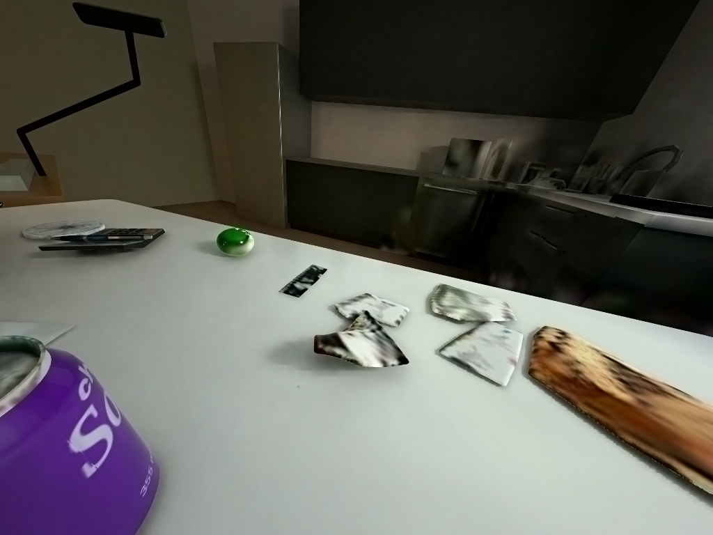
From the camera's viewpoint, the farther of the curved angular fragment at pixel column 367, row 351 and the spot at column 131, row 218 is the spot at column 131, row 218.
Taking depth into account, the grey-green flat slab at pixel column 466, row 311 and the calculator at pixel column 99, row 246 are sixty centimetres apart.
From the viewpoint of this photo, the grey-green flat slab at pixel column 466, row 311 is thirty-three centimetres away.
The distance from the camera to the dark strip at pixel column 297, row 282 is thirty-seven centimetres.
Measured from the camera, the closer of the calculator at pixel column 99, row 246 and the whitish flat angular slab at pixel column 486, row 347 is the whitish flat angular slab.
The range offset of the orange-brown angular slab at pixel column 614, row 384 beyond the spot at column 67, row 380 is fifteen centimetres.
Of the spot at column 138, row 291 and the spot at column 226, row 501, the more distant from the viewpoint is the spot at column 138, row 291.
